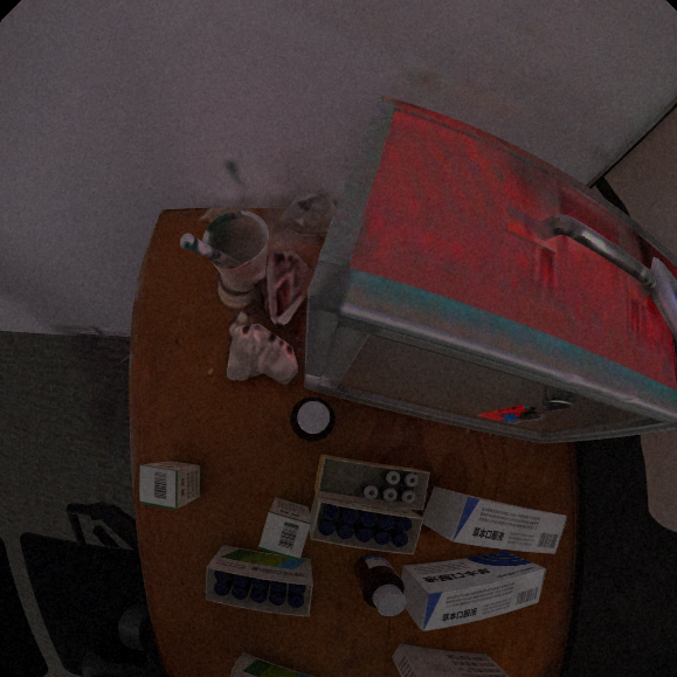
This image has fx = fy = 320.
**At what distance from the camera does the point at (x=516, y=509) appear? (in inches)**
10.5

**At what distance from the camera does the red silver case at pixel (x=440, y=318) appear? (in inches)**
5.2

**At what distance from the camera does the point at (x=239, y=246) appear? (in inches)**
15.2

